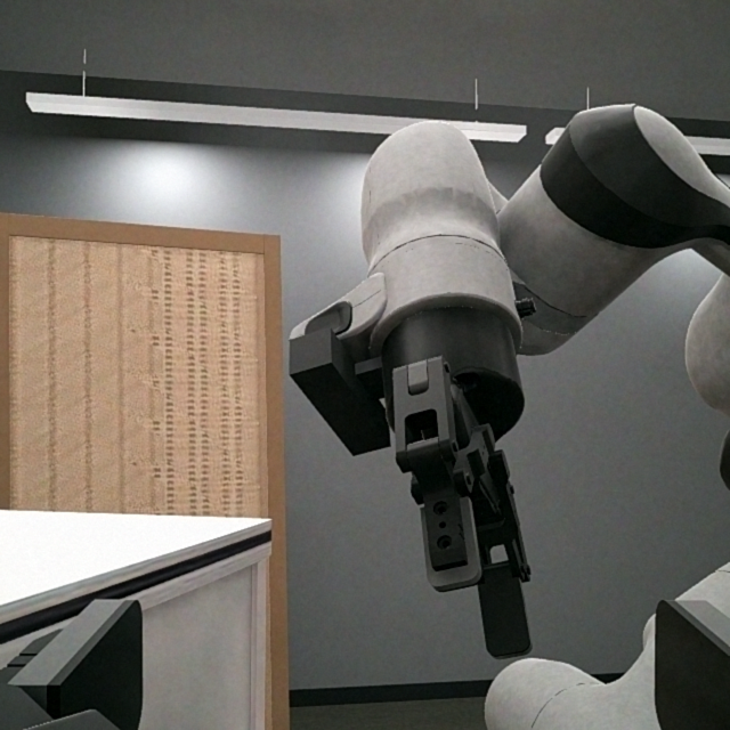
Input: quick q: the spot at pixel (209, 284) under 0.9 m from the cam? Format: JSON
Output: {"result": false}
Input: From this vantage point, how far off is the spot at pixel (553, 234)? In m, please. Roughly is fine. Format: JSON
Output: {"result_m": 0.5}
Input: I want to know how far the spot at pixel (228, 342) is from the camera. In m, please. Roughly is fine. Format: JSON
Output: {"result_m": 1.5}
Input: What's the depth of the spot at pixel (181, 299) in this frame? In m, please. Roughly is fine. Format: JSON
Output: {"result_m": 1.5}
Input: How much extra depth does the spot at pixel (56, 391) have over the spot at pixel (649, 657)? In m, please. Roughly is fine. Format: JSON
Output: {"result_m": 0.7}
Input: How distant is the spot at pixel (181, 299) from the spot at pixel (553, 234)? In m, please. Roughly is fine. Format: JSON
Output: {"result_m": 1.1}
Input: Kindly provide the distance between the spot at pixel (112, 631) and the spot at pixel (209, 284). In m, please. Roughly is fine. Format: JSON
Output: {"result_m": 1.4}
